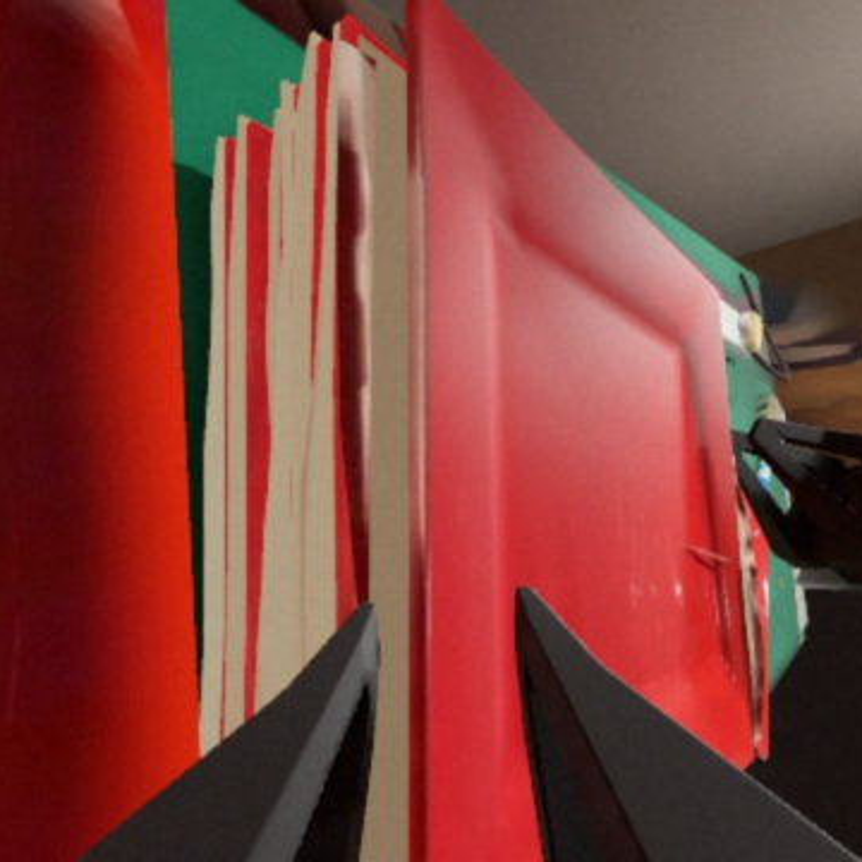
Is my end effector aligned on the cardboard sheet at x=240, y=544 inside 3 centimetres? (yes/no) no
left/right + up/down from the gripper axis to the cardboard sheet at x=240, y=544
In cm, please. left 6.0 centimetres, then down 1.4 centimetres
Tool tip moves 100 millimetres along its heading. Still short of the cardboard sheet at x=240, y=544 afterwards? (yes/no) no
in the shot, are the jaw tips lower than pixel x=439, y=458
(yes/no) yes
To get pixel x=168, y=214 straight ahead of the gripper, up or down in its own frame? up
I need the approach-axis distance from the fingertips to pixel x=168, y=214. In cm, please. around 5.8 centimetres
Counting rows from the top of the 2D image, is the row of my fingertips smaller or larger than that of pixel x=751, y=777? smaller
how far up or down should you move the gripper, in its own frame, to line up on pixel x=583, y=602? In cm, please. down 4.9 centimetres
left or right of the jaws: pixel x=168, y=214 left
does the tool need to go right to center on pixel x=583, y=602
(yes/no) yes
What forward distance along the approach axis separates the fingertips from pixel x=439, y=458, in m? around 0.023 metres
